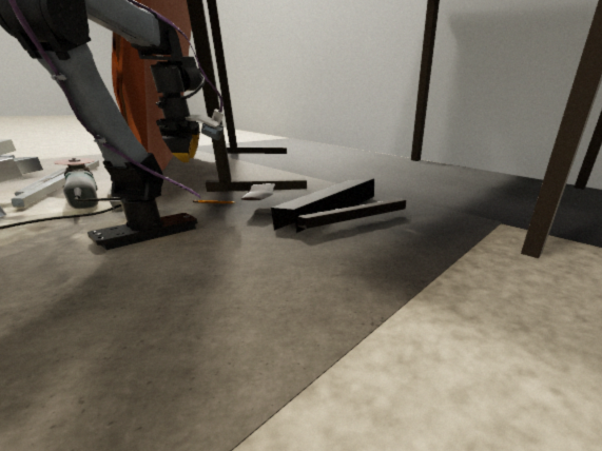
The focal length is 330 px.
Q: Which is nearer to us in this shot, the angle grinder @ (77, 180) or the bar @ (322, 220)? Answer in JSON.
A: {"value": "bar"}
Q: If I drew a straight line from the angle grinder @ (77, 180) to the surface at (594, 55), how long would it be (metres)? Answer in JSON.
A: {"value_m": 1.194}
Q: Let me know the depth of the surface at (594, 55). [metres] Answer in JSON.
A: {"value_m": 0.521}
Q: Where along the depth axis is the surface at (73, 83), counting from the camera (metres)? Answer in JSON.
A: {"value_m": 0.694}
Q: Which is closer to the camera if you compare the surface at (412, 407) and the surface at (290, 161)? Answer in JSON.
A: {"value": "surface at (412, 407)"}
